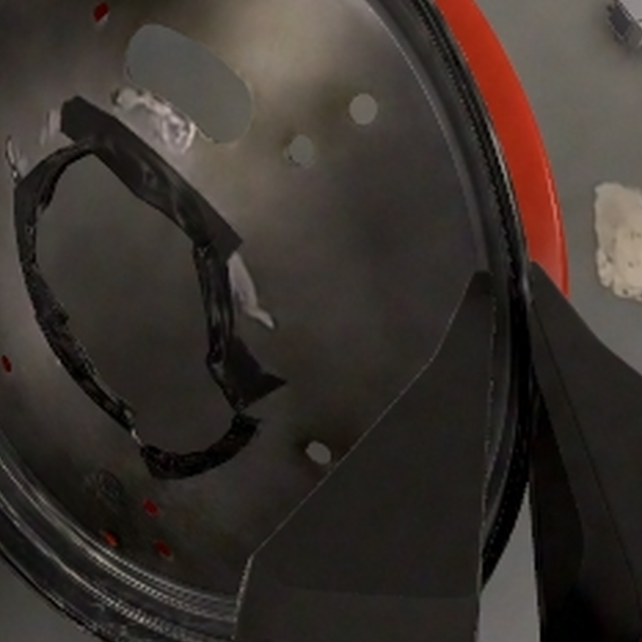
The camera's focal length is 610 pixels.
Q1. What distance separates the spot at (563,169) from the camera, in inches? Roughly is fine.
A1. 12 in

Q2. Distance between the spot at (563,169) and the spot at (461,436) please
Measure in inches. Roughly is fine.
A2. 11 in

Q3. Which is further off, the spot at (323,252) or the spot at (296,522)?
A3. The spot at (323,252)

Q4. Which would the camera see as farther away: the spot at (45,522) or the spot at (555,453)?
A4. The spot at (45,522)

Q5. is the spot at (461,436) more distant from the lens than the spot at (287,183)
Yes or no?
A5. No

